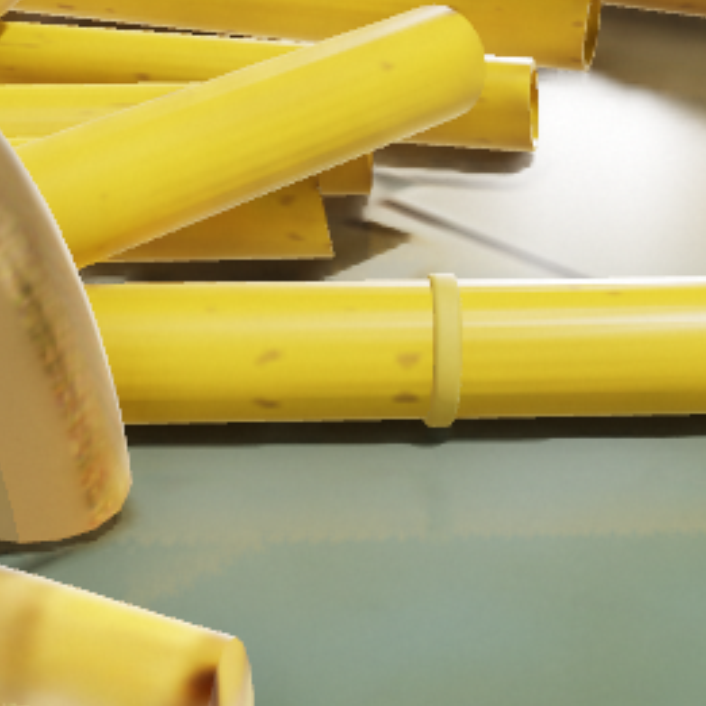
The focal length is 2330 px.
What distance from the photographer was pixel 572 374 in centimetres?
33.0

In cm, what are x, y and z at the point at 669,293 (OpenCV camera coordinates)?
(4.6, -0.9, 33.5)

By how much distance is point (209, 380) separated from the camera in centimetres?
32.7

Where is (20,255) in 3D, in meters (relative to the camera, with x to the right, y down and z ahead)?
(-0.039, -0.012, 0.279)

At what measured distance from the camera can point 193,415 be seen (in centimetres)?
33.0

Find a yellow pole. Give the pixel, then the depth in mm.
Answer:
(163,142), 335 mm

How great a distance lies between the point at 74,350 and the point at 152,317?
0.119 ft

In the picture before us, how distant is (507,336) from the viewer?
1.081ft

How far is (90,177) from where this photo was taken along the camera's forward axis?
325mm

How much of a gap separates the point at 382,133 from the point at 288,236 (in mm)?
25

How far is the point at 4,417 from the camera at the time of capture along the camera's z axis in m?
0.292

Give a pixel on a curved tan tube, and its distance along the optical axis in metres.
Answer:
(79,704), 0.250 metres

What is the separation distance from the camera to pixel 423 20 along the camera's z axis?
37.8 cm

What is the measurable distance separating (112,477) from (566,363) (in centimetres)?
6.7

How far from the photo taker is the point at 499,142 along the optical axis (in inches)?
16.78
